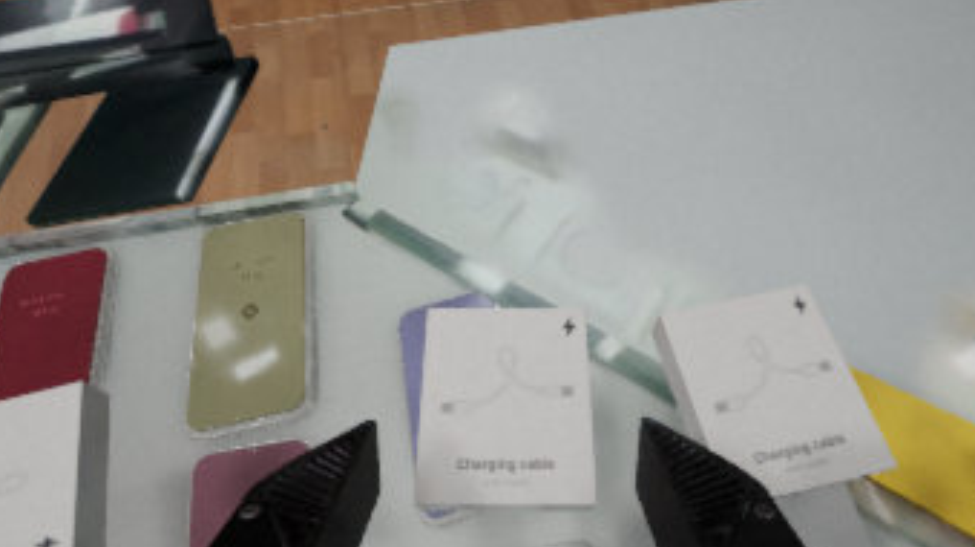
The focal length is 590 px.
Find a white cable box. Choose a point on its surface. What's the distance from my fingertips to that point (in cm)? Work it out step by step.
Where the fingertips would meet: pixel (508, 434), depth ≈ 20.9 cm
White cable box: pixel (493, 375), depth ≈ 23.8 cm
Ahead = object depth − fingertip depth = 23.8 − 20.9 = 2.9 cm
Right of the fingertips ≈ -0.6 cm
Down from the fingertips ≈ -1.6 cm
Straight-line distance = √(ahead² + right² + down²) = √(2.9² + (-0.6)² + (-1.6)²) = 3.4 cm
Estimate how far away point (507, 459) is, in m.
0.222
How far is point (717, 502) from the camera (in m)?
0.149
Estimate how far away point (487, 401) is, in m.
0.233
